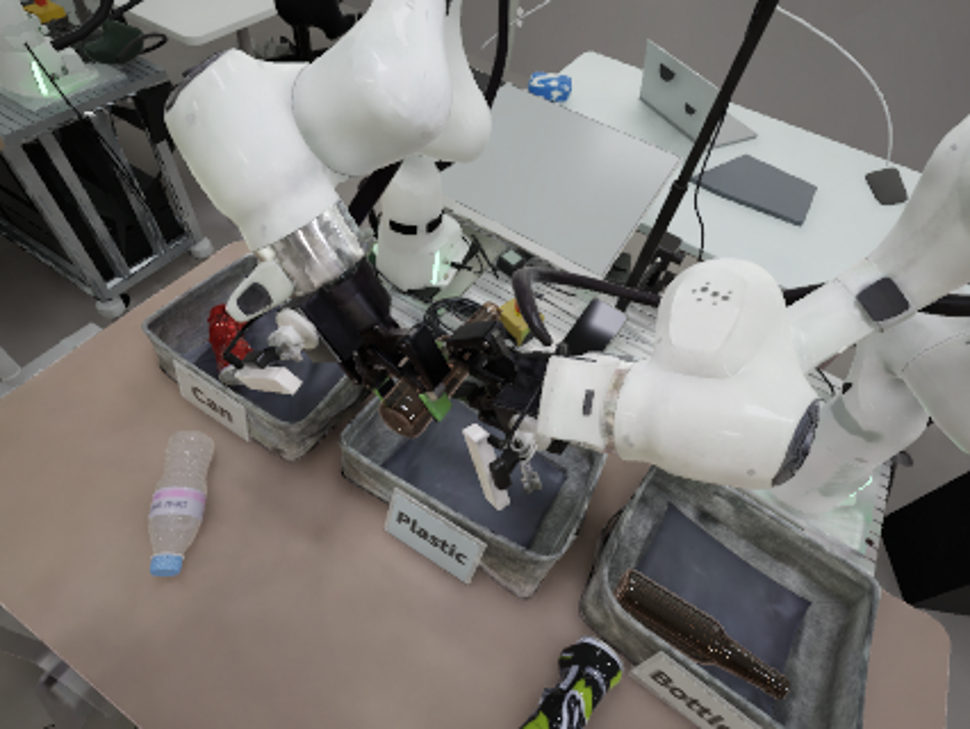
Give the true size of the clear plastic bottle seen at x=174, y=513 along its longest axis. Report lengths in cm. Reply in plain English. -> Estimated 14.5 cm.
